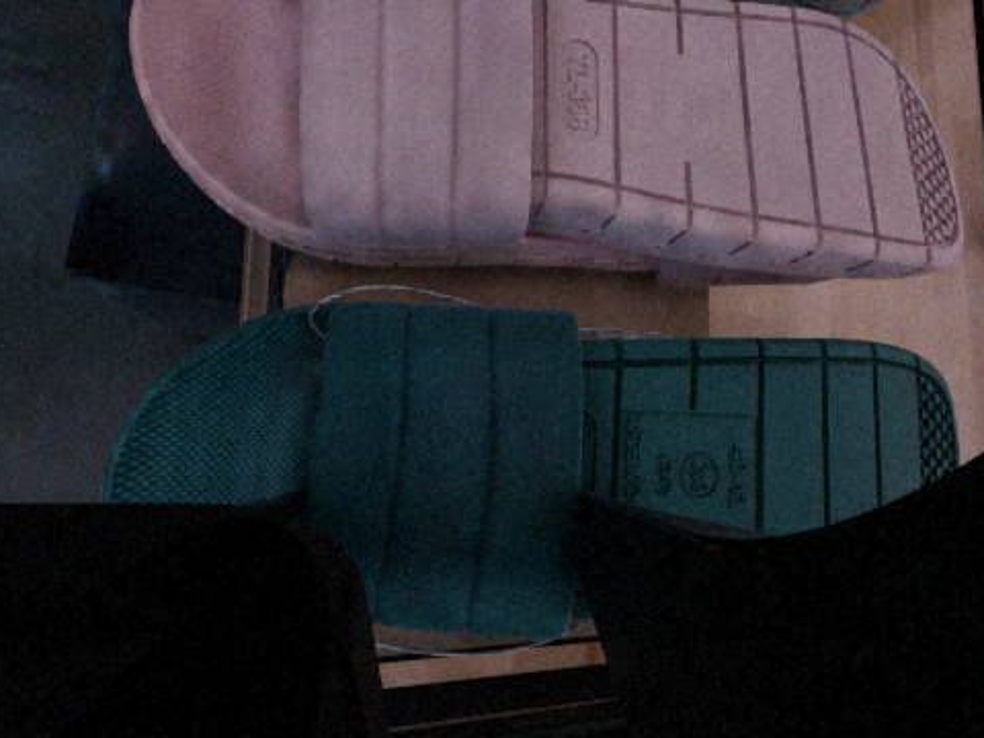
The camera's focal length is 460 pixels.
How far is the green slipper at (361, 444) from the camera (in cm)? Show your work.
Real span ≈ 12.9 cm
Edges: (152, 384), (577, 506)
Apparent span = sqrt((577 - 152)^2 + (506 - 384)^2) = 442 px
Depth = focal length * real span / apparent span = 460 * 12.9 / 442 = 13.4 cm
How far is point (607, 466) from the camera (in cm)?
13.9
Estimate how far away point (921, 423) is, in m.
0.176
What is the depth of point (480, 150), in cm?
13.8
